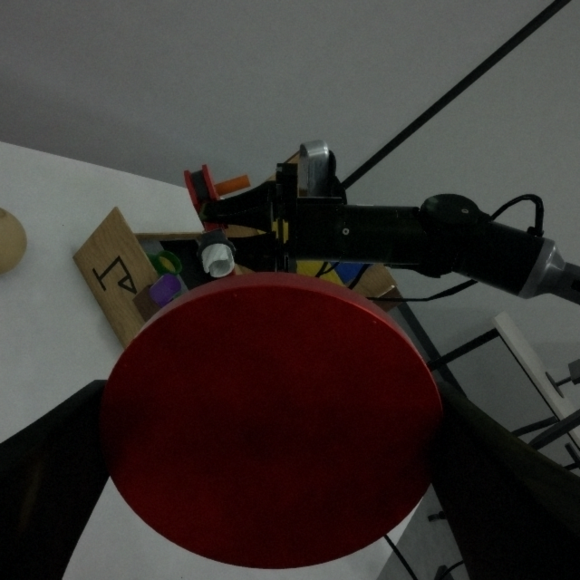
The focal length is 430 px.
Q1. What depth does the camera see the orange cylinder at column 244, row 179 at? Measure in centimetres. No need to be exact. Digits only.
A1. 45

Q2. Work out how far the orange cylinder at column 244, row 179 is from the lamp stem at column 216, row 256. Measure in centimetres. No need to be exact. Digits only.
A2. 13

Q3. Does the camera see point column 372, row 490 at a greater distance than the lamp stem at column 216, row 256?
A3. No

